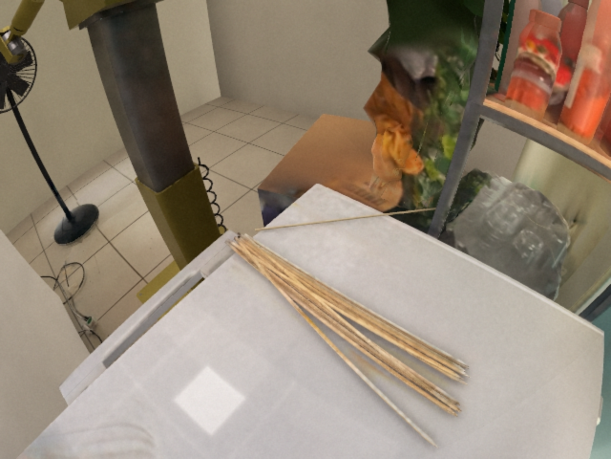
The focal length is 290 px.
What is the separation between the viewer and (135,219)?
1.76 m

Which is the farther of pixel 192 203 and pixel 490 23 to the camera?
pixel 192 203

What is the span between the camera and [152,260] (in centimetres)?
151.4

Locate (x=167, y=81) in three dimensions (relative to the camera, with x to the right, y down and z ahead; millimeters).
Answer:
(-297, -318, 530)

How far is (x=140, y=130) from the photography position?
53.2 centimetres

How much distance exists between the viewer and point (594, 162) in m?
0.20

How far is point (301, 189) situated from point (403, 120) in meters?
0.22

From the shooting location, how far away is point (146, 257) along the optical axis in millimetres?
1528

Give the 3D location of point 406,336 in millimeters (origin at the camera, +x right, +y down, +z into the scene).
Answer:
(110, 116, 294)

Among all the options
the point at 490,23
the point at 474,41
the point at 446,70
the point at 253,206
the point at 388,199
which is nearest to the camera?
the point at 490,23

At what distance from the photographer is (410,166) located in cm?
43.0

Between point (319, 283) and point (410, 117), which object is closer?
point (319, 283)

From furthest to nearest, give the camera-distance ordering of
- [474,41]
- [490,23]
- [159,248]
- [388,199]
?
[159,248] → [388,199] → [474,41] → [490,23]

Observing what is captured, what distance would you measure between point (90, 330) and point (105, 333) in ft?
0.28

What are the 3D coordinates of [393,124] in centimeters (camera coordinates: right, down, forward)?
(13.1, -15.5, 40.5)

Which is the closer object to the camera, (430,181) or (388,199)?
(430,181)

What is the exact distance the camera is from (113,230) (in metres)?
1.68

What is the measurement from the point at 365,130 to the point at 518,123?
1.567ft

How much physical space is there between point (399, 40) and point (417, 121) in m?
0.12

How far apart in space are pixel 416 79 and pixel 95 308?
1.71 metres

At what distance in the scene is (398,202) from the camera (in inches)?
19.24

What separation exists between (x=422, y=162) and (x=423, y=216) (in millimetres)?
103

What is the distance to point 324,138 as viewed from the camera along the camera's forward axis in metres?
0.67
